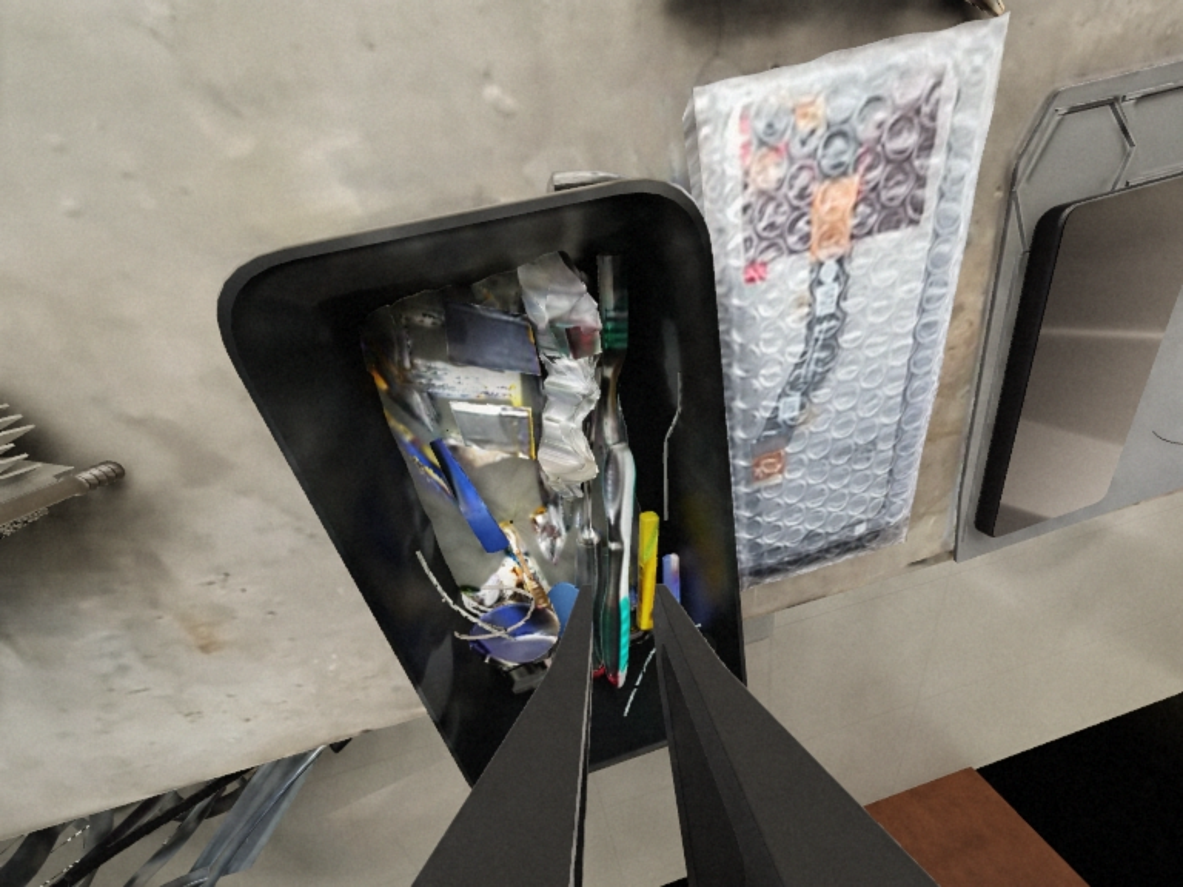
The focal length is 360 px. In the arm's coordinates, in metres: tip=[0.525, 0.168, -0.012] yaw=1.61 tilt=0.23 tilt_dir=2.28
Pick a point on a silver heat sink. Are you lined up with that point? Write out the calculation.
Silver heat sink: pixel (36, 478)
Going straight down, the gripper lands at: (593, 516)
Gap right in the image ≈ -0.167 m
Gap up in the image ≈ 0.037 m
Image right, in the arm's axes = (cos(yaw), sin(yaw)) = (cos(1.61), sin(1.61)) = (-0.039, 0.999)
Image up, in the arm's axes = (-sin(yaw), cos(yaw)) = (-0.999, -0.039)
Move = gap right × image right + gap up × image up = -0.167 × (-0.039, 0.999) + 0.037 × (-0.999, -0.039) = (-0.030, -0.168) m
Target = tip + move = (0.525, 0.168) + (-0.030, -0.168) = (0.495, 0.000) m
Distance to move = √((-0.030)² + (-0.168)²) = 0.171 m
Lined up (within 0.02 m)? 0.171 ≥ 0.02, so no
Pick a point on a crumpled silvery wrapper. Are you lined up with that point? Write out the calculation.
Crumpled silvery wrapper: pixel (572, 322)
Going straight down, the gripper lands at: (593, 516)
Gap right in the image ≈ -0.010 m
Gap up in the image ≈ 0.078 m
Image right, in the arm's axes = (cos(yaw), sin(yaw)) = (cos(1.61), sin(1.61)) = (-0.039, 0.999)
Image up, in the arm's axes = (-sin(yaw), cos(yaw)) = (-0.999, -0.039)
Move = gap right × image right + gap up × image up = -0.010 × (-0.039, 0.999) + 0.078 × (-0.999, -0.039) = (-0.078, -0.013) m
Target = tip + move = (0.525, 0.168) + (-0.078, -0.013) = (0.447, 0.155) m
Distance to move = √((-0.078)² + (-0.013)²) = 0.079 m
Lined up (within 0.02 m)? 0.079 ≥ 0.02, so no
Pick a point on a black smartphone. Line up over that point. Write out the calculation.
Black smartphone: pixel (1134, 257)
Going straight down, the gripper lands at: (593, 516)
Gap right in the image ≈ 0.231 m
Gap up in the image ≈ 0.101 m
Image right, in the arm's axes = (cos(yaw), sin(yaw)) = (cos(1.61), sin(1.61)) = (-0.039, 0.999)
Image up, in the arm's axes = (-sin(yaw), cos(yaw)) = (-0.999, -0.039)
Move = gap right × image right + gap up × image up = 0.231 × (-0.039, 0.999) + 0.101 × (-0.999, -0.039) = (-0.110, 0.227) m
Target = tip + move = (0.525, 0.168) + (-0.110, 0.227) = (0.415, 0.395) m
Distance to move = √((-0.110)² + 0.227²) = 0.252 m
Lined up to begin with (within 0.02 m)? 0.252 ≥ 0.02, so no
